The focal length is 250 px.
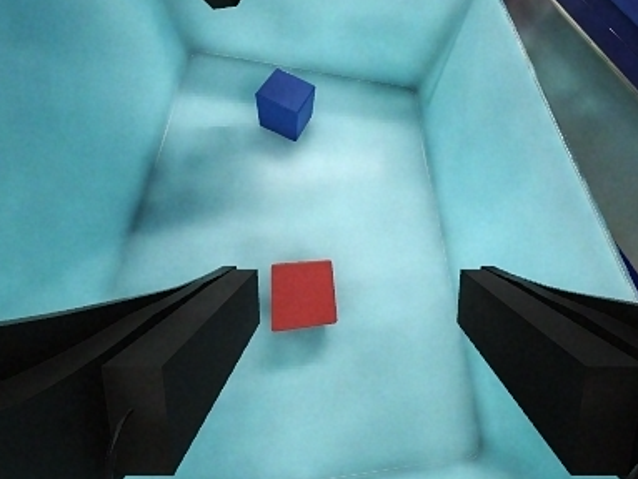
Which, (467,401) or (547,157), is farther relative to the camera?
(467,401)

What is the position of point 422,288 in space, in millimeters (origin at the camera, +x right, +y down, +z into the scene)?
(80, 33, 179)

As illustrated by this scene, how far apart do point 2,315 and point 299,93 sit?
7.20 inches

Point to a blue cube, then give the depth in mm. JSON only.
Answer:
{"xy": [294, 97], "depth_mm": 173}

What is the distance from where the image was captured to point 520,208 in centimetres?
12.3

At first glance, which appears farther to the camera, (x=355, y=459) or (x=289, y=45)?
(x=289, y=45)

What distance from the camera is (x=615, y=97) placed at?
0.132 m

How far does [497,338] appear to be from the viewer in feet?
0.204

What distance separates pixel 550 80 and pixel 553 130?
0.120 m

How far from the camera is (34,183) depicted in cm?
11.4

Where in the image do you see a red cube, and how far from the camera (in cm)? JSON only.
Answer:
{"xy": [297, 286], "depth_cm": 13.9}

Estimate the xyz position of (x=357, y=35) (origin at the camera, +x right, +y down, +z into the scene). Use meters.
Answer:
(0.037, -0.182, 0.191)

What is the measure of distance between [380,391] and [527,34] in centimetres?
29.9

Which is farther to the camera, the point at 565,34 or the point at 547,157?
the point at 565,34

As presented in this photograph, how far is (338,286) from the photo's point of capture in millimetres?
175

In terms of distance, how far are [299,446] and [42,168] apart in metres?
0.181

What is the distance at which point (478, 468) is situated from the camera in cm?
14.7

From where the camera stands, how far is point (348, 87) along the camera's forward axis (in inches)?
8.86

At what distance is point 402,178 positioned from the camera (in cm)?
20.3
